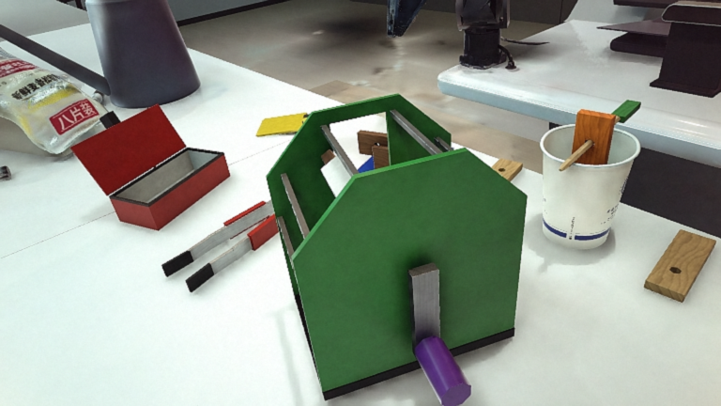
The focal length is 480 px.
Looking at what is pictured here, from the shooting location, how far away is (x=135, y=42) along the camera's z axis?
0.778m

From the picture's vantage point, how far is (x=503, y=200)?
266mm

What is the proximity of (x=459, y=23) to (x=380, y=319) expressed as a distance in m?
0.650

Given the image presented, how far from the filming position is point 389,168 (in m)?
0.234

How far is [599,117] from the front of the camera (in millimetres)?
357

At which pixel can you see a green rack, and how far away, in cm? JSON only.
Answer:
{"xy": [447, 229], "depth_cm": 26.4}

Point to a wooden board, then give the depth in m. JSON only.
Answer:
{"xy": [673, 273], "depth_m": 0.357}

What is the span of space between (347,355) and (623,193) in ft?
2.237

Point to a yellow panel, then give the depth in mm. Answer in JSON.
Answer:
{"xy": [281, 125], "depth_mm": 685}

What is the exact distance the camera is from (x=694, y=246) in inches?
14.94

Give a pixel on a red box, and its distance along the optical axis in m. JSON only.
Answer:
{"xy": [145, 147], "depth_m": 0.543}

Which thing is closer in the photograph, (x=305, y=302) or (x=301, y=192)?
(x=305, y=302)

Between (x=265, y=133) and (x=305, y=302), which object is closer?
(x=305, y=302)

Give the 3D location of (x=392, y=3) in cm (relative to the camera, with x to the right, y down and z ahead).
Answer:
(3.5, -21.4, 51.4)

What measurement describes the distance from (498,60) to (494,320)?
614 millimetres

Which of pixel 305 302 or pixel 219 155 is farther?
pixel 219 155

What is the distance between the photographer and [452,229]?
26.6cm

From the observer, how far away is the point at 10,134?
696 mm

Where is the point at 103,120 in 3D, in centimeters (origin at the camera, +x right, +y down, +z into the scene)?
(-28.2, -9.0, 52.5)

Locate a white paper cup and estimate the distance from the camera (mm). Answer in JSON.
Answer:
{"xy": [581, 214], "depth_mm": 380}

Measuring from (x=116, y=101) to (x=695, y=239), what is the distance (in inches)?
33.43

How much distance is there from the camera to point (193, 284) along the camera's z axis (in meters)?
0.402
